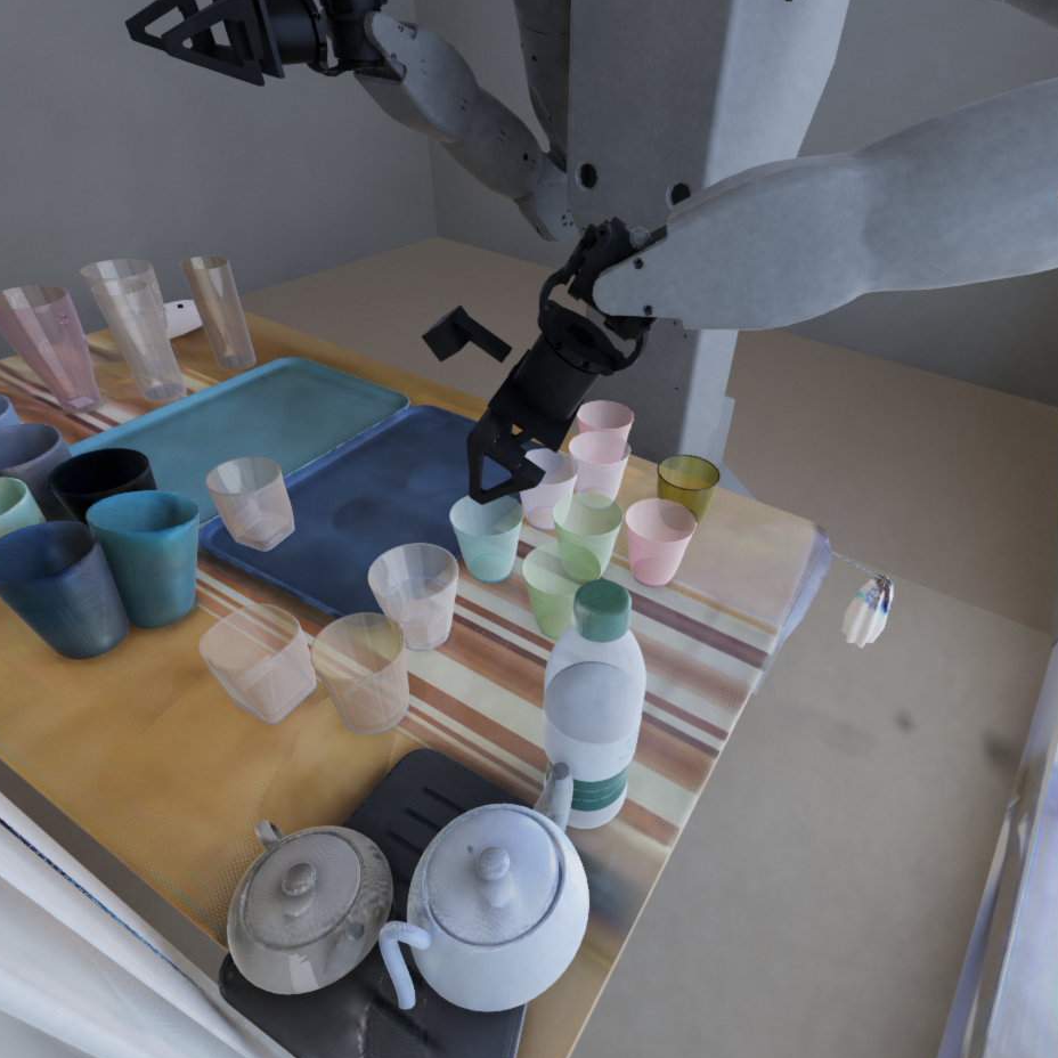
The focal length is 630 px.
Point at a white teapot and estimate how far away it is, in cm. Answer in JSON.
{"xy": [495, 987], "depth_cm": 33.7}
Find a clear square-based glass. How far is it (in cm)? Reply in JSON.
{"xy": [237, 651], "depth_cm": 53.3}
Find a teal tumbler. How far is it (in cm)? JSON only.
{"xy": [147, 561], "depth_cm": 54.9}
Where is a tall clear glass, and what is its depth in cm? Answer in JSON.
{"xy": [234, 356], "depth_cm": 96.2}
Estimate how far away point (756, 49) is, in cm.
64.5
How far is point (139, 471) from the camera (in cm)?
63.9
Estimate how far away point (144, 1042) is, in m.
0.155
